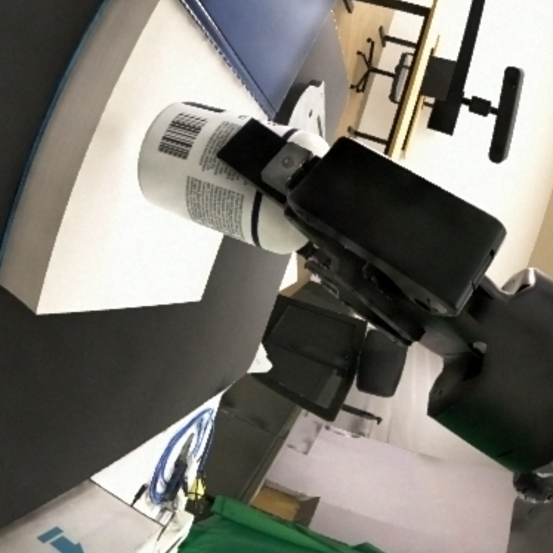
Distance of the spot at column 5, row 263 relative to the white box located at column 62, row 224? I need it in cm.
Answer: 5.3
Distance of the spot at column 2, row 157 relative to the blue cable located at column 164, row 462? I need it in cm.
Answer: 62.0
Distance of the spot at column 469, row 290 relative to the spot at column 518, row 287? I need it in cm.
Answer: 5.7
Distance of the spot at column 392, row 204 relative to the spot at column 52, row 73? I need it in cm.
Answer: 21.0
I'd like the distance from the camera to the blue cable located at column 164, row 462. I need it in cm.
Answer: 67.8
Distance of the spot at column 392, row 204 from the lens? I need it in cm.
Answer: 10.8
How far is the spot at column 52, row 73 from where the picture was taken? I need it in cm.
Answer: 20.0
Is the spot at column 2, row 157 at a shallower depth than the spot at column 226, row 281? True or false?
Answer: true
